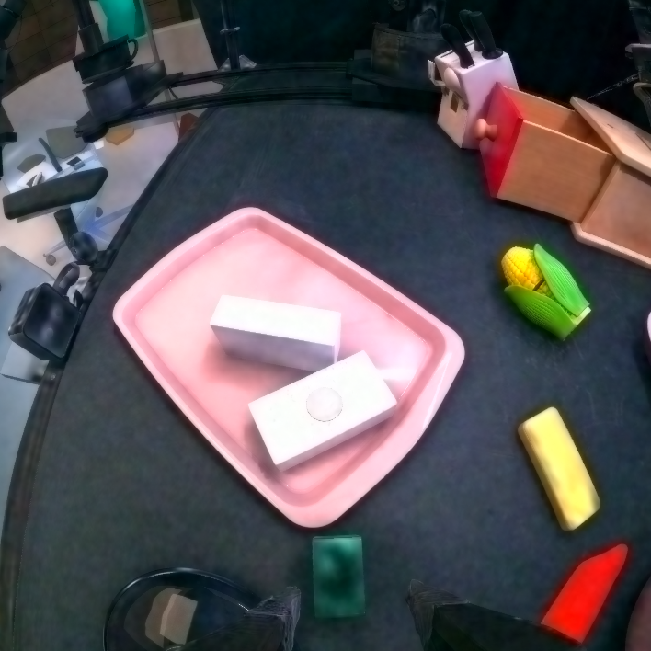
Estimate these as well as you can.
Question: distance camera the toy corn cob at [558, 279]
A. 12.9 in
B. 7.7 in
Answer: B. 7.7 in

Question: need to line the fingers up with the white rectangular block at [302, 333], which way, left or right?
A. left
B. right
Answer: A. left

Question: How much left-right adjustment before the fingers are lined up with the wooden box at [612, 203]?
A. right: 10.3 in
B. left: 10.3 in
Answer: A. right: 10.3 in

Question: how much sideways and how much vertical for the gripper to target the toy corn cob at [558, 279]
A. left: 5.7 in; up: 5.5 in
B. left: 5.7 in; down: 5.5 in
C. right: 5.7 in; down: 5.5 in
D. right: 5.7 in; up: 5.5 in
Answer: D. right: 5.7 in; up: 5.5 in

